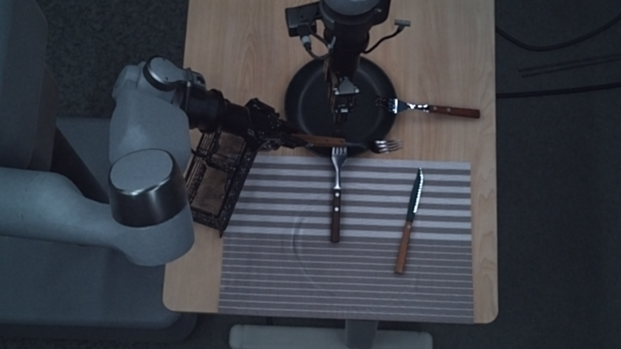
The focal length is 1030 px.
Prompt: Camera distance of the knife at [415, 197]? A rough figure will do.
Response: The knife at [415, 197] sits about 1.9m away.

Prompt: Give me the range from the camera to point [614, 89]. A rough figure will do.
Response: Its depth is about 2.6m.

Prompt: Out of point [98, 132] and the wooden handled utensil at [374, 149], which one is the farther away?
Response: Point [98, 132], it's more distant.

Prompt: So how much further back is point [508, 185] than the wire cutlery basket at [207, 162], then? A rough figure will do.
Response: Just about 0.7m.

